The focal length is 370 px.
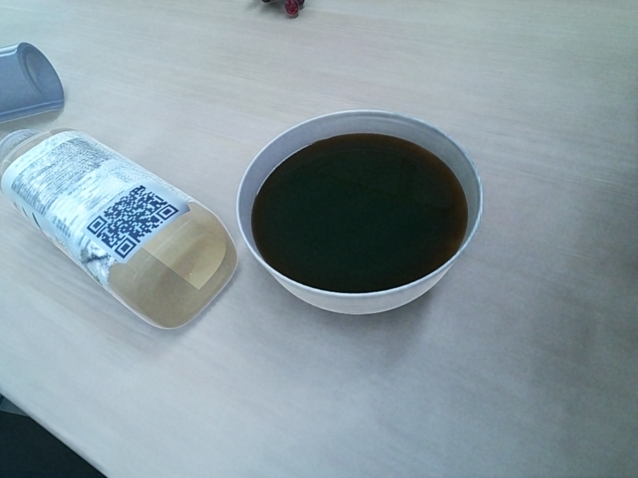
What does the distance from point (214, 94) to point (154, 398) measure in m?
0.262

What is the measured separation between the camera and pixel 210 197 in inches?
10.35

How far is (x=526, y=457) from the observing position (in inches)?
6.10

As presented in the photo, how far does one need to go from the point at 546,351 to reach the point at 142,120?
34.6cm

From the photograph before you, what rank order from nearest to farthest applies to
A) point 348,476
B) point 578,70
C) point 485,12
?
point 348,476 < point 578,70 < point 485,12

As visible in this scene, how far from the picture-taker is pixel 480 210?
158 millimetres

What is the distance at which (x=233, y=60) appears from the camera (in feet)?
1.204

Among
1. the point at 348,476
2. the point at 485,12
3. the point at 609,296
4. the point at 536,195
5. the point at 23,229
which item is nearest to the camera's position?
the point at 348,476

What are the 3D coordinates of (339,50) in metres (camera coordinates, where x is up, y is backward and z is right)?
(0.182, -0.354, 0.020)

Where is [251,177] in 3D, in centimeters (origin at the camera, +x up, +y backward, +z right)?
(3.3, -19.3, -3.6)

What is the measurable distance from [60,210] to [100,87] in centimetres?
24.6

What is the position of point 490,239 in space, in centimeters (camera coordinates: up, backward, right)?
(-0.1, -21.7, 10.1)

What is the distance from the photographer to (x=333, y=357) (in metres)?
0.188

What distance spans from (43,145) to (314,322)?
0.619 ft

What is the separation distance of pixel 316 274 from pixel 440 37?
29.6cm

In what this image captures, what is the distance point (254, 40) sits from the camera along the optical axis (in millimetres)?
384

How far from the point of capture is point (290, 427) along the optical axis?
6.79 inches

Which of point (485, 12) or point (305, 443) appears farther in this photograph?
point (485, 12)

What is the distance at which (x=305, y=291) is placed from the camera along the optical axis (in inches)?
5.93

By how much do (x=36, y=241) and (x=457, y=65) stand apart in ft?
1.180

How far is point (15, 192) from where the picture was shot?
0.661ft

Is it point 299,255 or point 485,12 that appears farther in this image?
point 485,12

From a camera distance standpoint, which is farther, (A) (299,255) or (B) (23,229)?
(B) (23,229)
